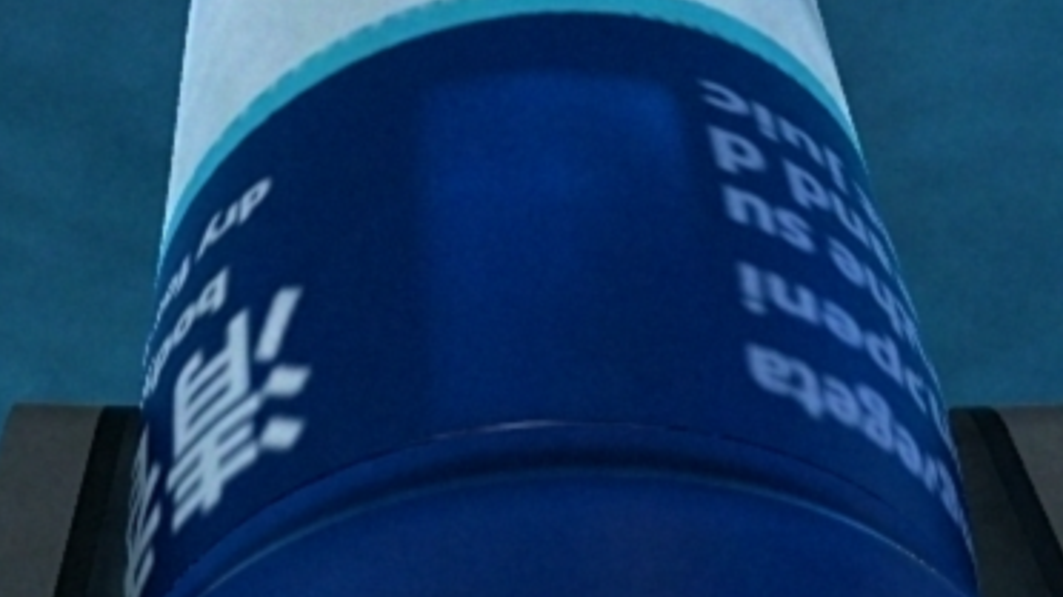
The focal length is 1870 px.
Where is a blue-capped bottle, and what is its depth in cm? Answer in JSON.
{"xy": [415, 198], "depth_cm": 9.6}
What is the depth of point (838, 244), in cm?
10.0
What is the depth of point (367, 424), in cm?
8.7
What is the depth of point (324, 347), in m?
0.09
